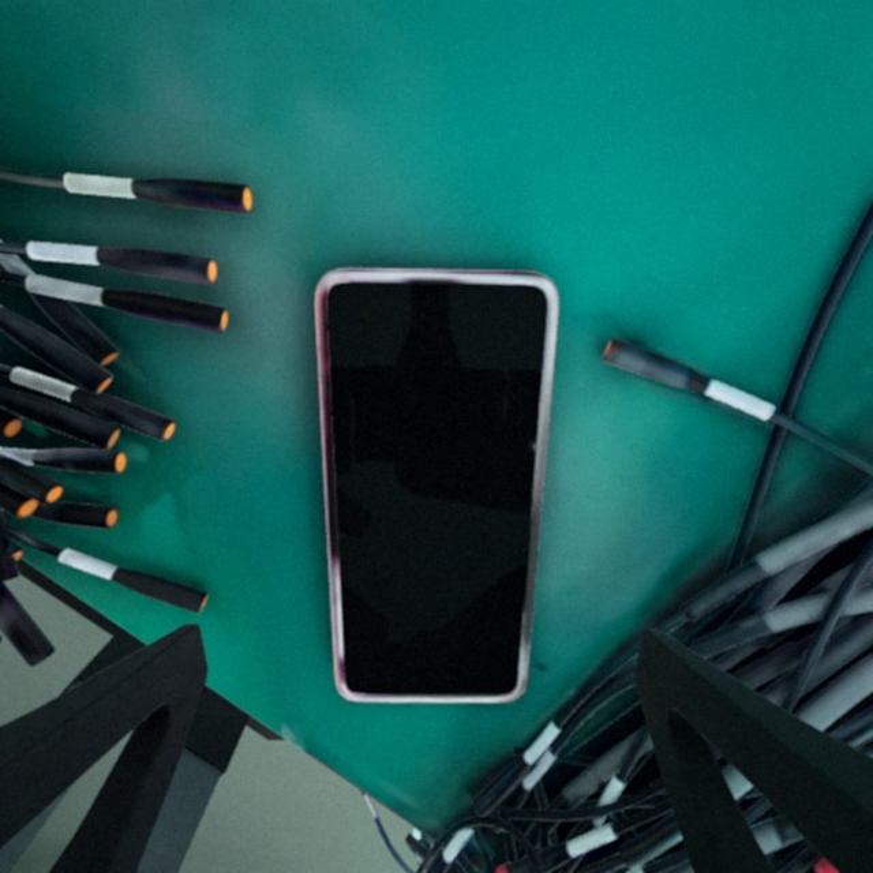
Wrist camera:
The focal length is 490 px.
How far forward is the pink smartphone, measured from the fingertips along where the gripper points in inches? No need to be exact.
3 inches
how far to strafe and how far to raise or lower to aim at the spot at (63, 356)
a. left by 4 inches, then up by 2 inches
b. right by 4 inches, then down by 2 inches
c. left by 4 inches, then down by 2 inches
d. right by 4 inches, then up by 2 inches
a
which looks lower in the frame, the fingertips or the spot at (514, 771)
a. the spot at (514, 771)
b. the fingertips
a
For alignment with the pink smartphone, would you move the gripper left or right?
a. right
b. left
a
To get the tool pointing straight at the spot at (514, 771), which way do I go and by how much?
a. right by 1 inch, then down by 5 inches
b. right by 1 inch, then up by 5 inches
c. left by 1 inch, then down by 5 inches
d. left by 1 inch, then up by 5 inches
a
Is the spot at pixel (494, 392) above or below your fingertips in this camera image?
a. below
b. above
b
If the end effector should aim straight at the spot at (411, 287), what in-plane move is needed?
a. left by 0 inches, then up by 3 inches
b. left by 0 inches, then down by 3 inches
a
